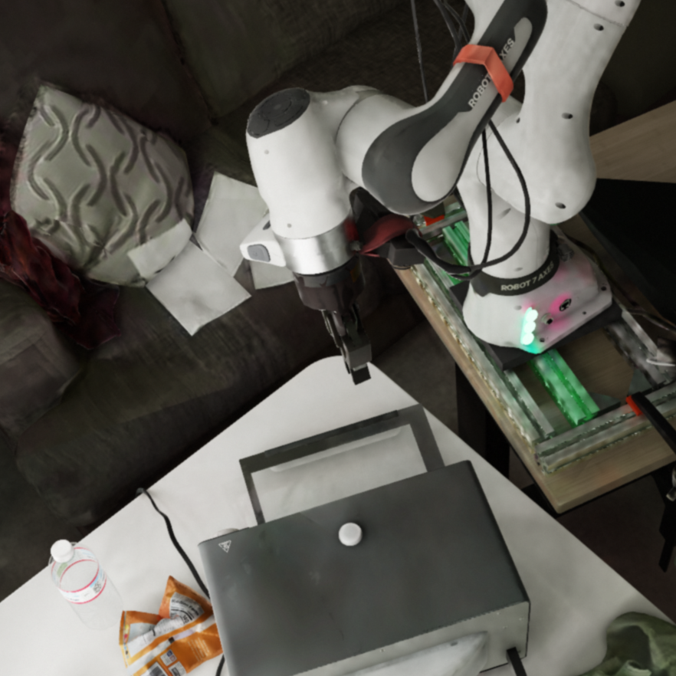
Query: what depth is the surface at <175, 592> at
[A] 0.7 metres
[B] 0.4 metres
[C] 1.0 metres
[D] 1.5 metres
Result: [D] 1.5 metres
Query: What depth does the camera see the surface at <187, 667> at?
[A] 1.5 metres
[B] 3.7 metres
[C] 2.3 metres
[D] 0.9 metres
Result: [A] 1.5 metres
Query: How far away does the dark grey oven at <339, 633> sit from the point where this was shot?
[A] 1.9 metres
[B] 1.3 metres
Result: [B] 1.3 metres
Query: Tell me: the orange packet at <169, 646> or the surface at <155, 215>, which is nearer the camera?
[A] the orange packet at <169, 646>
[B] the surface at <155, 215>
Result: [A] the orange packet at <169, 646>
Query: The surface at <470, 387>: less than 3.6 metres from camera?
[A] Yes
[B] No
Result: [A] Yes
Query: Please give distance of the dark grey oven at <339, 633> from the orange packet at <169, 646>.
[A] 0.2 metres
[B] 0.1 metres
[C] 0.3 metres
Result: [C] 0.3 metres
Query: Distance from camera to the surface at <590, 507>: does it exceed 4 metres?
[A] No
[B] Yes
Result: [A] No
